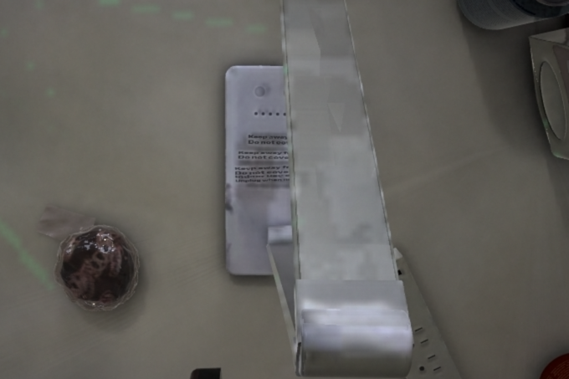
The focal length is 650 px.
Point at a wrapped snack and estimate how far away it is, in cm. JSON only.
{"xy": [85, 274], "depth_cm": 55.0}
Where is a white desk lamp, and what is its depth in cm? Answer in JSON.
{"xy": [326, 230], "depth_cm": 22.5}
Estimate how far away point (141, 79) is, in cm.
55.2
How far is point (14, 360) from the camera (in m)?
0.61
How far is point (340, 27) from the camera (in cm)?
31.6
